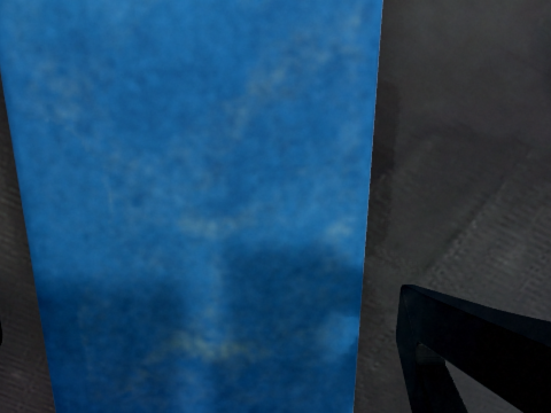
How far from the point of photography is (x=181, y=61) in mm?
105

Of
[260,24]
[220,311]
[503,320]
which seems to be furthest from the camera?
[220,311]

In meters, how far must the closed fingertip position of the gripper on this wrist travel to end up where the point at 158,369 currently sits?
0.018

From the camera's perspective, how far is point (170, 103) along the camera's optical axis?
0.352 ft

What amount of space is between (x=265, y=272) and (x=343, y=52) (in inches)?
1.90

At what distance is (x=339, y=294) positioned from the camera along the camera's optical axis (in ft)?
0.404

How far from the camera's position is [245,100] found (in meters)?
0.108

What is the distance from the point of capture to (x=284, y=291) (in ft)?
0.402

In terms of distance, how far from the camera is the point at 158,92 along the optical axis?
10.6 cm

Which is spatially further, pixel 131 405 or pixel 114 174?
pixel 131 405

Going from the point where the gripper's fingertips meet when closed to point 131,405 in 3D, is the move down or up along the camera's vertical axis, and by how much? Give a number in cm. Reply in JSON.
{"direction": "down", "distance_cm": 2.4}

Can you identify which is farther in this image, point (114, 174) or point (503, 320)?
point (114, 174)

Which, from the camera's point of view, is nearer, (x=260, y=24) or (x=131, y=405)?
(x=260, y=24)

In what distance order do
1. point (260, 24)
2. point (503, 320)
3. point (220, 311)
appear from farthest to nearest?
point (220, 311), point (260, 24), point (503, 320)

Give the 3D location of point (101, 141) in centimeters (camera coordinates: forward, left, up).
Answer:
(11.0, 3.4, 1.3)

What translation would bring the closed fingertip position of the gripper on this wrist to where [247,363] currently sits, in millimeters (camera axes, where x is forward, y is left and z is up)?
(5, -11, -13)

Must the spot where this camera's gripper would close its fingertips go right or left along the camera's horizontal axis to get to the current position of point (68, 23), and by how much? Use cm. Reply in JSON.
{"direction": "left", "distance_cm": 2.1}

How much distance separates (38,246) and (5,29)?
4.4 cm

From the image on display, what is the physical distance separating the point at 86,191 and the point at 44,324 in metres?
0.035

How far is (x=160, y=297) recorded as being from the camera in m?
0.122

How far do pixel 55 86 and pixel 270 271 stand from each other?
0.057m

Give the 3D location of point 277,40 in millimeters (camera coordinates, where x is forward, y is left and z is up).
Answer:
(104, 0, 31)

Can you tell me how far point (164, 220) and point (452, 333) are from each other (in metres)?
0.060

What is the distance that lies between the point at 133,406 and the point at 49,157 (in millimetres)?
63

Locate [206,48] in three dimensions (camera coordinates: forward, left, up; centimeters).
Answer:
(10.4, 1.3, 2.9)

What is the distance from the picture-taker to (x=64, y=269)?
11.9 cm

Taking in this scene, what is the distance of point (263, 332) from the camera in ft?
0.414
